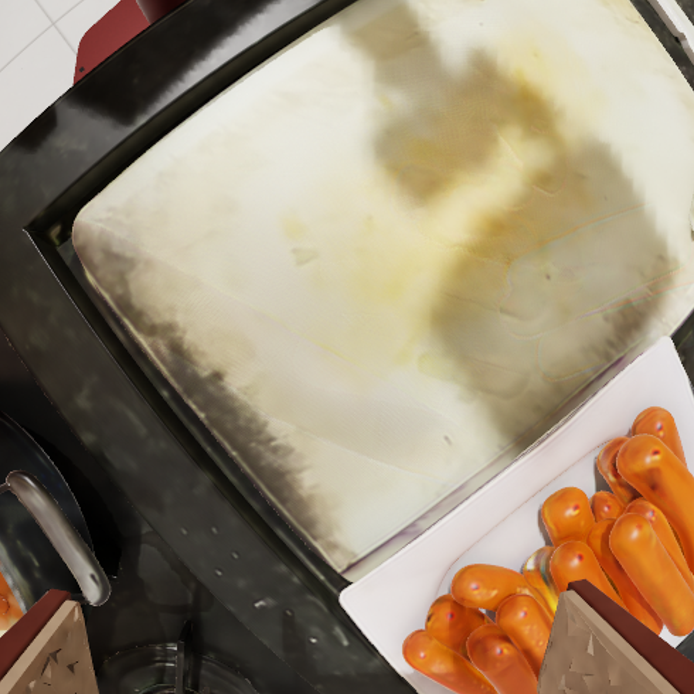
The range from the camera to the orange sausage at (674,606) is 216 mm.
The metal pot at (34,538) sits 222 mm from the camera.
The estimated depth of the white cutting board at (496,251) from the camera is 238 mm.
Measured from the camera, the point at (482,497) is 236 mm away.
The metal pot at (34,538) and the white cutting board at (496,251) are 284 mm apart.
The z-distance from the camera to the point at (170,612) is 354 mm.
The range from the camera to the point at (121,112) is 199 mm.
